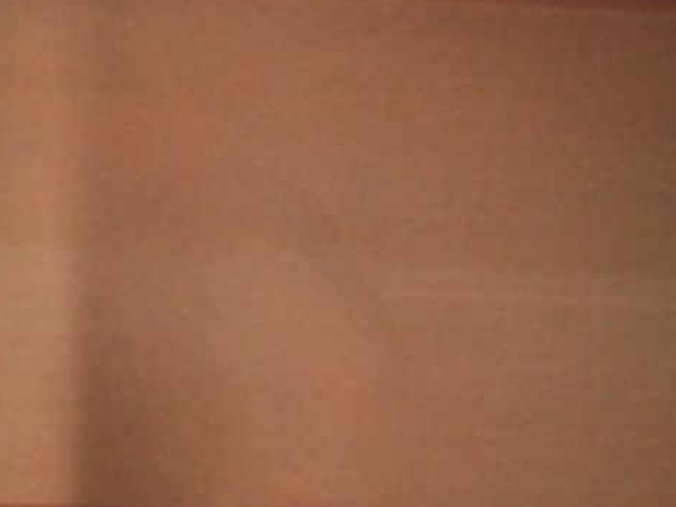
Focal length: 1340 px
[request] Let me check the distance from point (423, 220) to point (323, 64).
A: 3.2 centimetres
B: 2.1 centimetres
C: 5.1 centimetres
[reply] B
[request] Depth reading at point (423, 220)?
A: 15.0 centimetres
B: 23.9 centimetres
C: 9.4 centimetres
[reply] A
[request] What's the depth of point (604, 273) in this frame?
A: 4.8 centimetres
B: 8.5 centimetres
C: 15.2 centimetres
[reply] C
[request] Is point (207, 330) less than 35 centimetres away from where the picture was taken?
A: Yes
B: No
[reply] A
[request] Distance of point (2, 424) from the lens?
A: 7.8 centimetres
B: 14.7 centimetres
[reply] B
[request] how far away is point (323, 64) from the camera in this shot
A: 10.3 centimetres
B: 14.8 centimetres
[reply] B
